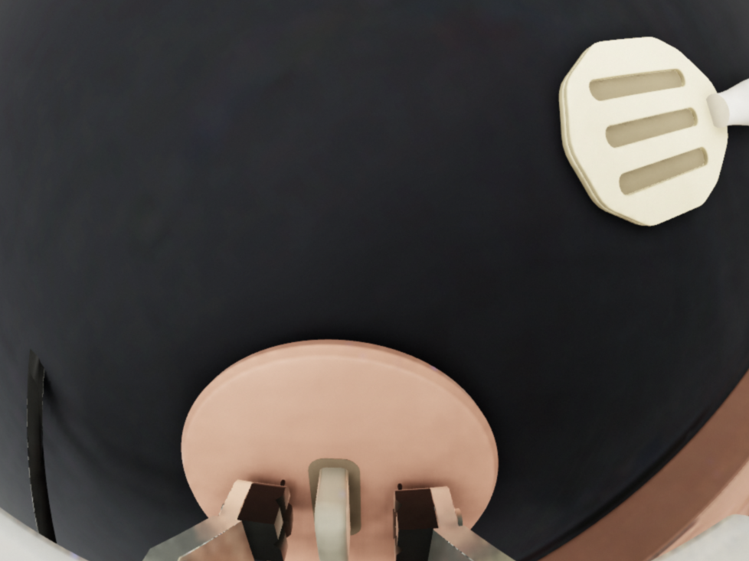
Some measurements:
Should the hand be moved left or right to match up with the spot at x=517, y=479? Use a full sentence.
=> The lateral correction needed for the spot at x=517, y=479 is to the right.
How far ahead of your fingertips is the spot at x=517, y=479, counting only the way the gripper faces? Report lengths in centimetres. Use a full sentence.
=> Along where the gripper points, the separation between its tips and the spot at x=517, y=479 is 2.0 centimetres.
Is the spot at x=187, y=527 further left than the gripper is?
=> yes
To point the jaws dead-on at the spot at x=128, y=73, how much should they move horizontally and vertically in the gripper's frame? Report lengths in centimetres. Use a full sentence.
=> In the tool frame, pointing the fingers straight at the spot at x=128, y=73 calls for a shift of 7.1 centimetres left and 12.8 centimetres up.
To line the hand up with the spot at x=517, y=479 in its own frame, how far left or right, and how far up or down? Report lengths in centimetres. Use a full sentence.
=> In the gripper frame, pointing the fingers straight at the spot at x=517, y=479 calls for a shift of 6.2 centimetres right and 1.4 centimetres down.
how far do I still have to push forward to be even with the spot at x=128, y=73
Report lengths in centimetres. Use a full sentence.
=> Moving straight along its axis, the tool tip reaches the level of the spot at x=128, y=73 after 1.9 centimetres.
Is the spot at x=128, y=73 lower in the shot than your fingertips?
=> No.
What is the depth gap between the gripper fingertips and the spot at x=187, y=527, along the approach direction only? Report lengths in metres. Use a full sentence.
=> The spot at x=187, y=527 lies ahead of the gripper tips, along the gripper axis, by 0.017 metres.
